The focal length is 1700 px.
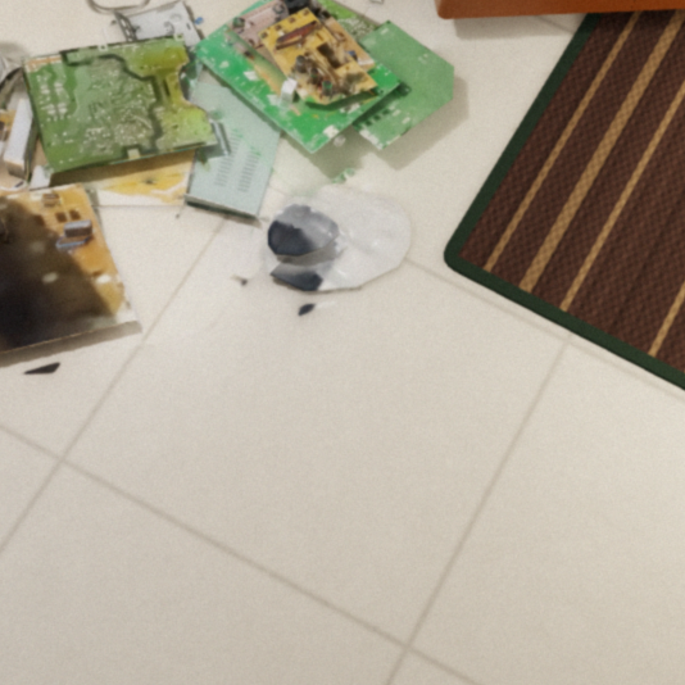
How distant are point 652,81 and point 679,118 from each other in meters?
0.070

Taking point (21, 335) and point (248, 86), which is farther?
point (248, 86)

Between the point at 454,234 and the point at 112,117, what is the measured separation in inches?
18.86

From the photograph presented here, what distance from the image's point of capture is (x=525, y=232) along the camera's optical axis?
7.433ft

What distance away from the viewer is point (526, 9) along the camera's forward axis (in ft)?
7.769

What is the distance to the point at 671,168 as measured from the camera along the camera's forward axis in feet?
7.682

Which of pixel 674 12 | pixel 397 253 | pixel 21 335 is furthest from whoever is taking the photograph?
pixel 674 12

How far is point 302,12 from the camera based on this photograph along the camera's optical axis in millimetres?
2299

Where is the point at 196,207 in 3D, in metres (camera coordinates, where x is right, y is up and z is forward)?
(-0.192, 0.178, 2.233)

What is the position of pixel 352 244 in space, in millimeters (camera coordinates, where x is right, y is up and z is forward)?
(13, 128, 2219)

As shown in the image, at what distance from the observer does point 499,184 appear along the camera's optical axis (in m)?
2.298

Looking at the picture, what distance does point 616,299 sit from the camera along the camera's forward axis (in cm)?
223.2

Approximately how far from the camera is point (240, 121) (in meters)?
2.304

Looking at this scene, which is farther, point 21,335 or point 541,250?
point 541,250

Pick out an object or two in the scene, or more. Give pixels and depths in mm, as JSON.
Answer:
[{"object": "yellow circuit board", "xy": [289, 39], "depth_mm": 2268}, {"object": "green circuit board", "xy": [94, 91], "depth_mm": 2256}, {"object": "scorched circuit board", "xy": [54, 289], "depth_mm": 2126}]

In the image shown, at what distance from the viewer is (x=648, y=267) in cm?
226.1

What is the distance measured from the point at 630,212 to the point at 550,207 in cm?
11.0

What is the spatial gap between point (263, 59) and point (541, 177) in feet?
1.350
